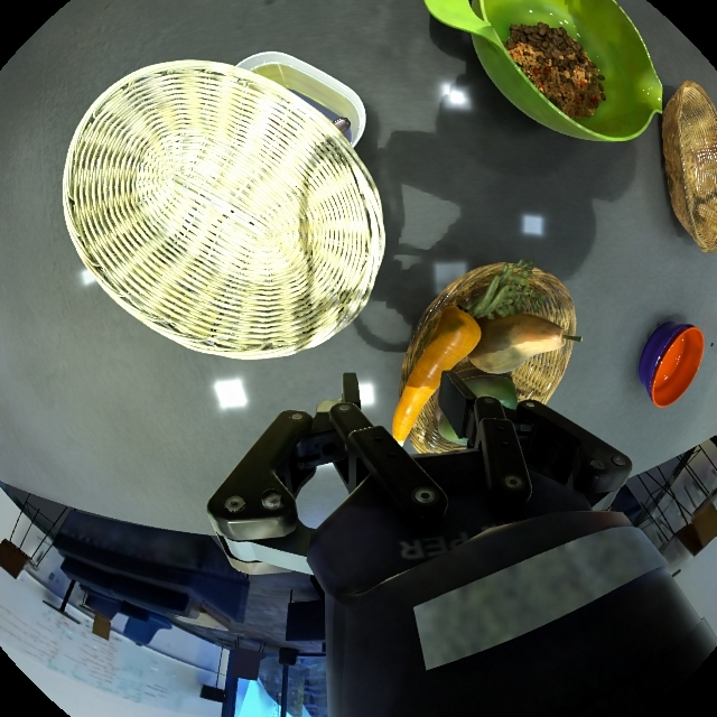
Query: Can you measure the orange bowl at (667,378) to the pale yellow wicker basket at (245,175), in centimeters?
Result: 64.5 cm
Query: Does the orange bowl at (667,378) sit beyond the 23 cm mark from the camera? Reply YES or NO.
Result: YES
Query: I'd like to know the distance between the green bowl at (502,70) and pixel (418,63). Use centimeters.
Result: 9.2 cm
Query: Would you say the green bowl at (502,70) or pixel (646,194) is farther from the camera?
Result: Pixel (646,194)
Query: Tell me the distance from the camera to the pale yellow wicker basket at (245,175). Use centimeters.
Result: 18.2 cm
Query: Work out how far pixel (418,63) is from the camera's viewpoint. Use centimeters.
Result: 19.6 cm
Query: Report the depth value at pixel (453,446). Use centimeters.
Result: 34.4 cm
